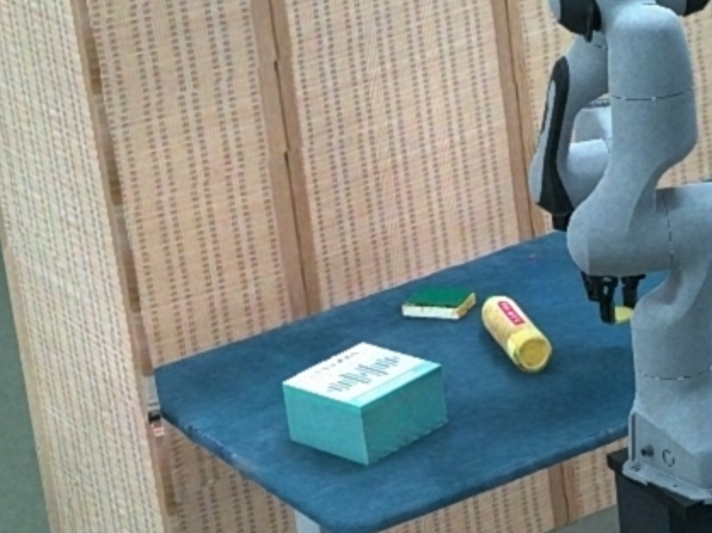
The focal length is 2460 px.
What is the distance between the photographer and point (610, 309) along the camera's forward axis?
3.716 m

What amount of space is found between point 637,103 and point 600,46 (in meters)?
0.218

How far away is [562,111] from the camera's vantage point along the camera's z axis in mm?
3441

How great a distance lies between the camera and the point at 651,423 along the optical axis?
10.862 feet

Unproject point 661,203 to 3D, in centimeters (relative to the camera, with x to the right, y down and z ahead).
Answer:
(40.0, -8.2, 322.7)

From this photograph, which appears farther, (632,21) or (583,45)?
(583,45)

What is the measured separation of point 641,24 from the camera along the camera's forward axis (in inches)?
123.83

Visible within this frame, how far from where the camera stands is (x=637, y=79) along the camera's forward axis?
315.5cm

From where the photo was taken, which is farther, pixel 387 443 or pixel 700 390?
pixel 387 443

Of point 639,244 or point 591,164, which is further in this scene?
point 591,164

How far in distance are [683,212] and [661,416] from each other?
284 millimetres

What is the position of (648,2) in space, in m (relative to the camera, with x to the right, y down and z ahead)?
(0.377, -0.341, 3.188)

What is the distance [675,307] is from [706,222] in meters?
0.125

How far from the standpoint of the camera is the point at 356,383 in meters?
3.552

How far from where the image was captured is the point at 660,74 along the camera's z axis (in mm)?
3150

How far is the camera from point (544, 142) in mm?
3500

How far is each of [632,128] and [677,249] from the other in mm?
173
